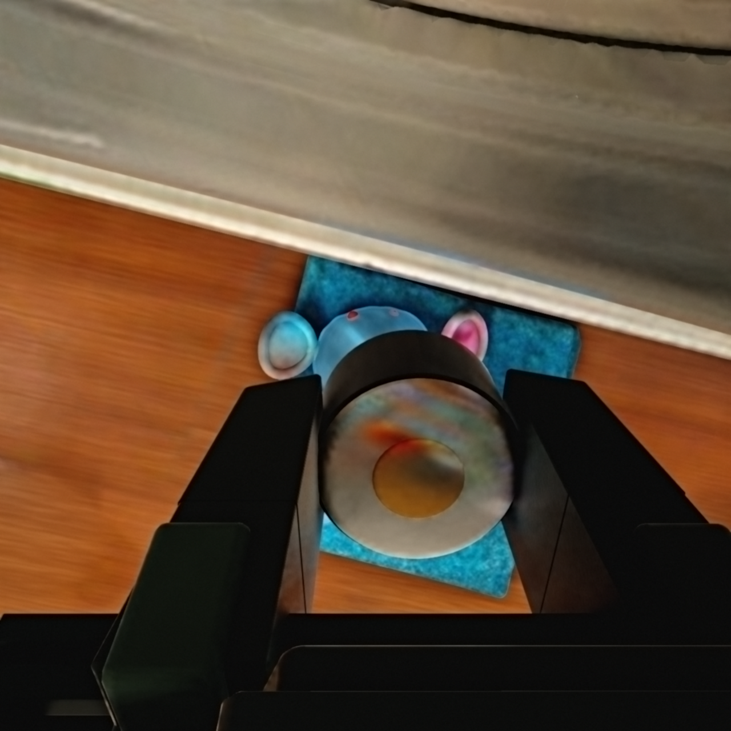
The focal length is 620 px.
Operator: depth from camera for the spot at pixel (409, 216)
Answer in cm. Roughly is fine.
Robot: Approximately 13 centimetres
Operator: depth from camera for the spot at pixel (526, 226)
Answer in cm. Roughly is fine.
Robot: Approximately 12 centimetres
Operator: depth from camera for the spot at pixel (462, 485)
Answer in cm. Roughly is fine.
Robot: Approximately 9 centimetres
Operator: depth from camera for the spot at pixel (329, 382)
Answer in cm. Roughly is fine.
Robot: Approximately 11 centimetres
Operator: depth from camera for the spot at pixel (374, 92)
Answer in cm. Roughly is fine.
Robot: Approximately 12 centimetres
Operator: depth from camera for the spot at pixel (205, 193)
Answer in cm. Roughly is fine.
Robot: Approximately 14 centimetres
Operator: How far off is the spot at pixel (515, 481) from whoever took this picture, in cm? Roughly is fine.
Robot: Approximately 9 centimetres
